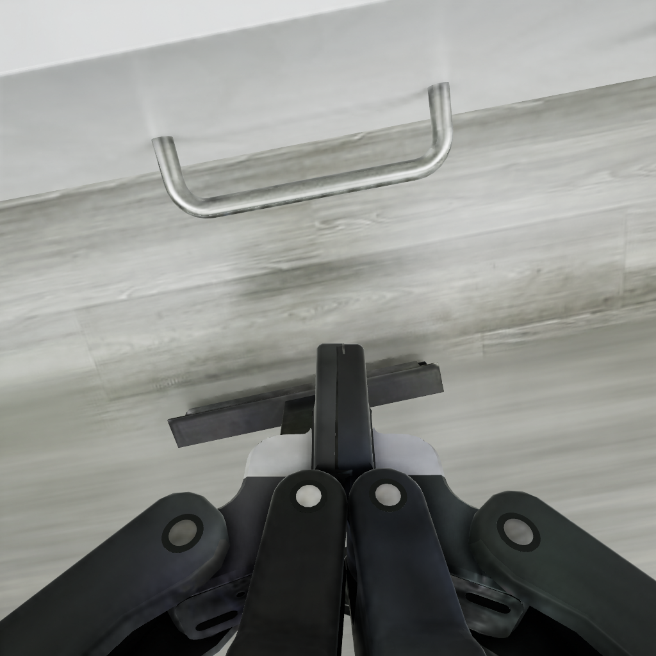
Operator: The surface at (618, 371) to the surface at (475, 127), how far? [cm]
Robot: 67.9 cm
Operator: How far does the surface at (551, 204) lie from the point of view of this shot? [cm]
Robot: 88.7 cm
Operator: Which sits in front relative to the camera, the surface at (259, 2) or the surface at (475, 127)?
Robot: The surface at (259, 2)
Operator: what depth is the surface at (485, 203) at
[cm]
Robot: 88.2 cm
